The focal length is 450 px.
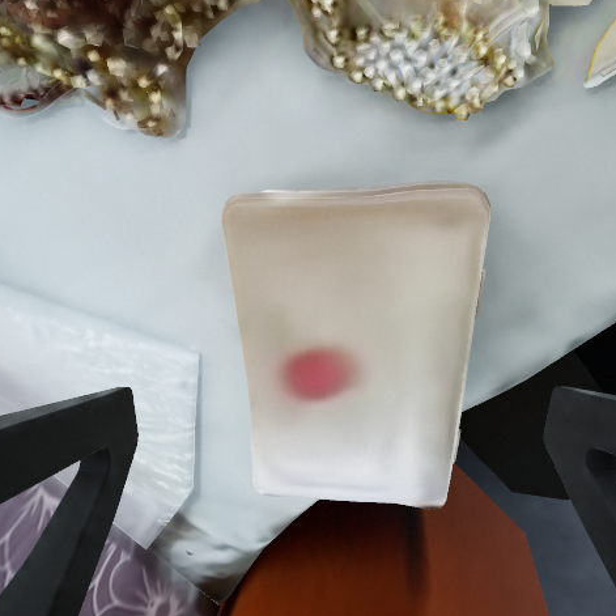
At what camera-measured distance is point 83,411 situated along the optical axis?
77 mm

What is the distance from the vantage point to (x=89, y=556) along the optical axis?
80 millimetres

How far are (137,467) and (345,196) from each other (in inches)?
6.62

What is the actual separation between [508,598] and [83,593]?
1.845 ft

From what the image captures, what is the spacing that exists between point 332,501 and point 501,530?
33.9 cm

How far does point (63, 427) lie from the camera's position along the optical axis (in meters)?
0.071

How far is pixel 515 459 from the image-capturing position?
75.2 centimetres

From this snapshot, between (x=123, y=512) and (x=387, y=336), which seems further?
(x=123, y=512)

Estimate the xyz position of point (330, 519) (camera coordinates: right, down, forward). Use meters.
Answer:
(0.018, 0.174, 0.371)

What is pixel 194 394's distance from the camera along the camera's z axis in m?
0.194

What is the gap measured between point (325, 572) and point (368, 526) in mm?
81

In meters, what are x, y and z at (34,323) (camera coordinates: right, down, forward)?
(-0.118, 0.007, 0.193)

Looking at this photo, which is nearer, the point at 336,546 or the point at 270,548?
the point at 270,548

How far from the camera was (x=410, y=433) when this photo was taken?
14.3 centimetres

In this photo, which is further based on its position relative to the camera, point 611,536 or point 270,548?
point 270,548

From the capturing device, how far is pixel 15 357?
201 millimetres

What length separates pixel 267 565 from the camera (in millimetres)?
298

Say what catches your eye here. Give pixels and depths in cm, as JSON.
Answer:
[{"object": "translucent box", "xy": [330, 287], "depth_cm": 12.6}]
